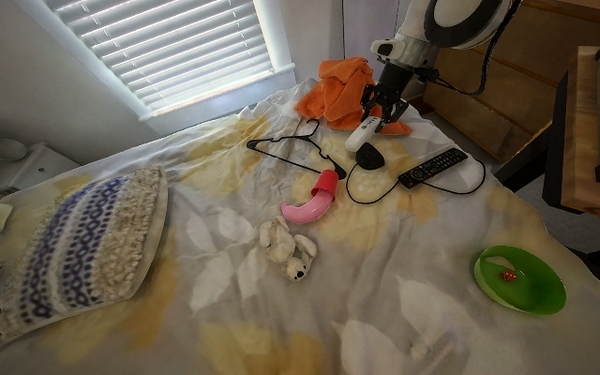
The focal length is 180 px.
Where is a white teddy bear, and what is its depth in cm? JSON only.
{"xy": [278, 231], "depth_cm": 49.6}
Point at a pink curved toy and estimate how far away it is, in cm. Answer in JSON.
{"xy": [321, 208], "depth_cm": 53.0}
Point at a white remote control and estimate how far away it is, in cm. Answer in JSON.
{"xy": [363, 133], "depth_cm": 55.3}
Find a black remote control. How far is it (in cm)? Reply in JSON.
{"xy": [445, 160], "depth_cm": 53.9}
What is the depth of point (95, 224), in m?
0.560
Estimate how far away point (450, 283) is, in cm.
39.1
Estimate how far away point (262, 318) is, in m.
0.443
